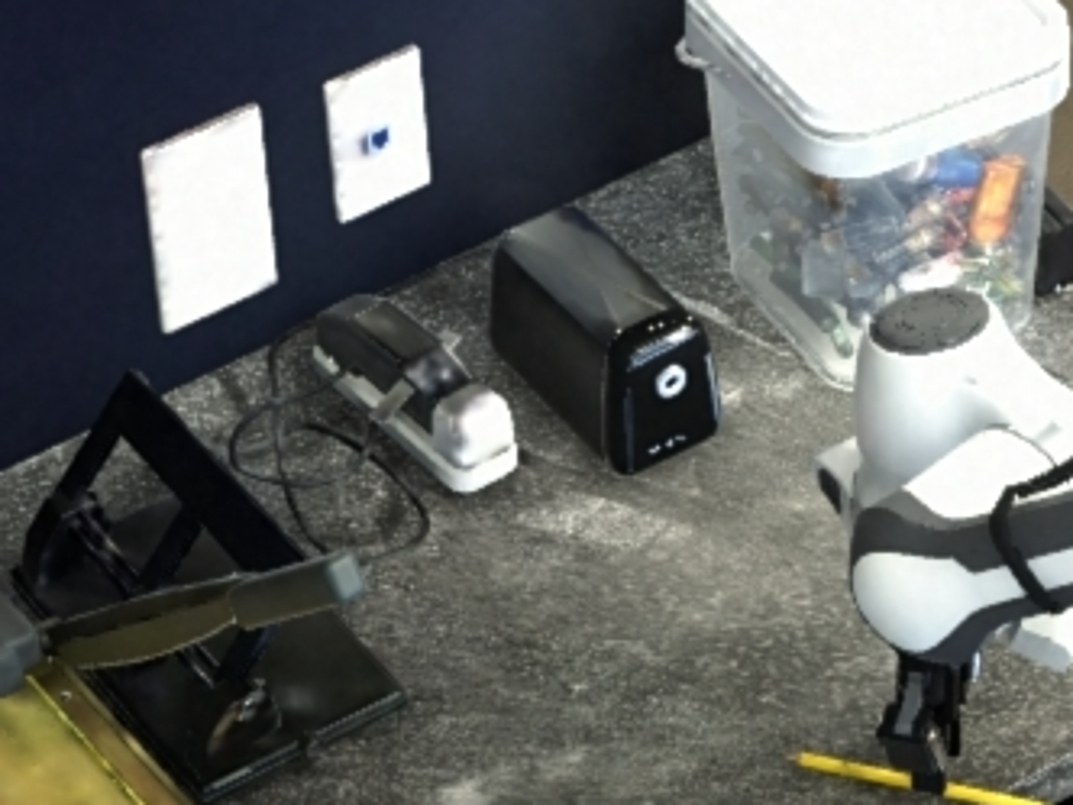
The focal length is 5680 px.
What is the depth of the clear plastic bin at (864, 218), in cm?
375.1
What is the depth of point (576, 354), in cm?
359.0
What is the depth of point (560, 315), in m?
3.596
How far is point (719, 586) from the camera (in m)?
3.530
